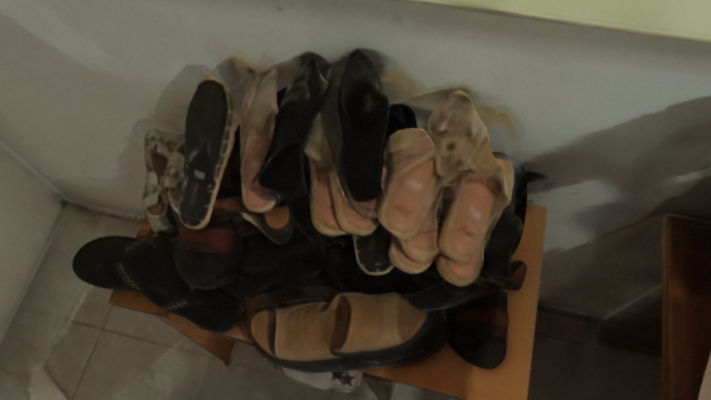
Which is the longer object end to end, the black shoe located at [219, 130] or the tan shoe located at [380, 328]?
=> The tan shoe, by longest dimension.
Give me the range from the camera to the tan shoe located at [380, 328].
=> 85.4 cm from the camera.
